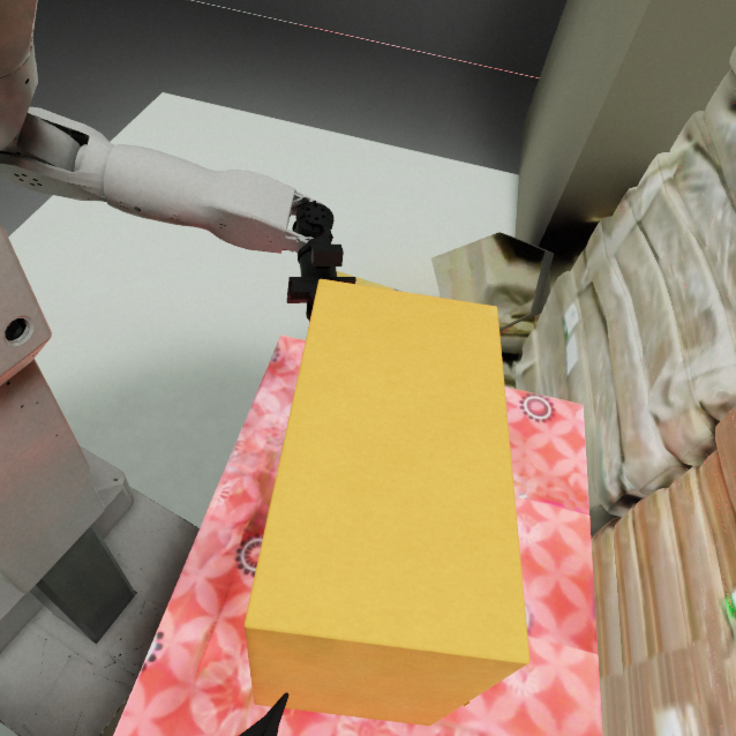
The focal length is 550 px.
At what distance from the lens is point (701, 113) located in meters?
1.16

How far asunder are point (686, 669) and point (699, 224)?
0.75 m

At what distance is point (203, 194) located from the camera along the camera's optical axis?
84.0 cm

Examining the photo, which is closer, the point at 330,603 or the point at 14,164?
the point at 330,603

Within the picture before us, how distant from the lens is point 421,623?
44.9 centimetres

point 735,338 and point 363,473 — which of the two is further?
point 735,338

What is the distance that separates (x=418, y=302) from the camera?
689 millimetres

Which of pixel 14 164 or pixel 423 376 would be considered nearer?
pixel 423 376

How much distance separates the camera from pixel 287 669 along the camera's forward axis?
20.92 inches

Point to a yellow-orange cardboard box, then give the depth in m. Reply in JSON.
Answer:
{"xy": [365, 460], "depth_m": 0.537}

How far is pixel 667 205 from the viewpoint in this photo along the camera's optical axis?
1122 millimetres

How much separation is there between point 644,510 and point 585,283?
663 mm

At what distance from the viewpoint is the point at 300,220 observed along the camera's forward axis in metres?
0.93

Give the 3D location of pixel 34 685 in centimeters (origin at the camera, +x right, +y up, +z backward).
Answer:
(-67.0, -63.8, -110.7)

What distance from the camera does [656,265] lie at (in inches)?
43.35

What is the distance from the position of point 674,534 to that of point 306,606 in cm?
69.7

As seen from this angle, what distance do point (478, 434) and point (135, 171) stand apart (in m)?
0.63

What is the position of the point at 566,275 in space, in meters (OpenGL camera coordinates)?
(0.577, 0.269, -1.600)
